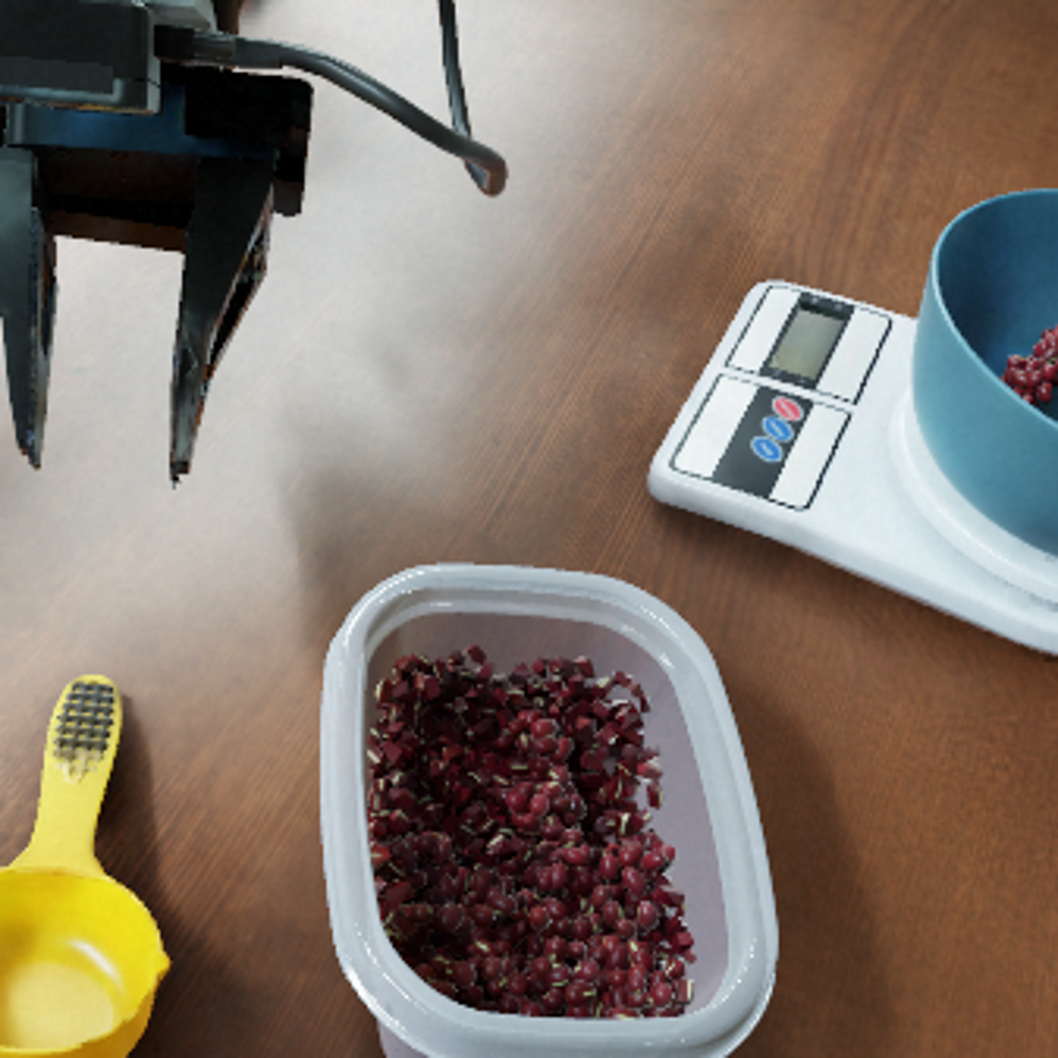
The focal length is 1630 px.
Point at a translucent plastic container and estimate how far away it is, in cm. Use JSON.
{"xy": [623, 629], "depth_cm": 49.9}
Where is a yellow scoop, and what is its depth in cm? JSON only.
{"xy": [14, 955], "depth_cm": 47.0}
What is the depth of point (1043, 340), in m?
0.646
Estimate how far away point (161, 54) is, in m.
0.378
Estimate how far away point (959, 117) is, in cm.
86.2
